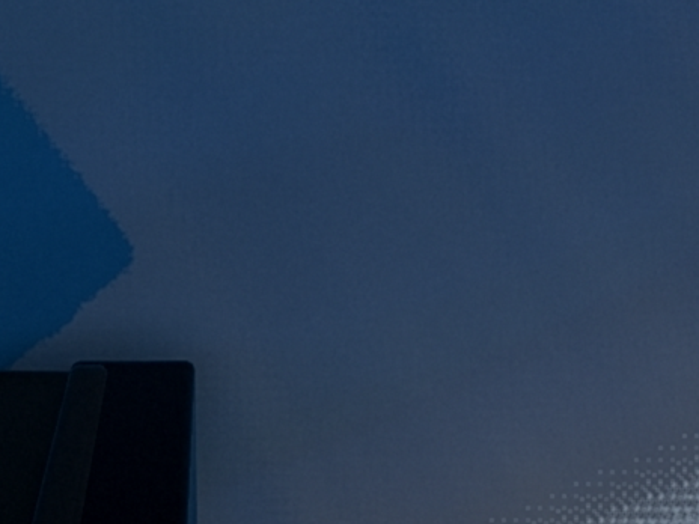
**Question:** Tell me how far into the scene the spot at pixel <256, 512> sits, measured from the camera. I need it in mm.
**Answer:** Approximately 128 mm

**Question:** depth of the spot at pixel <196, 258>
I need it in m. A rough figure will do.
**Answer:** Approximately 0.10 m

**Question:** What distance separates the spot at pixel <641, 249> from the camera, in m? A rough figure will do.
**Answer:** Approximately 0.12 m

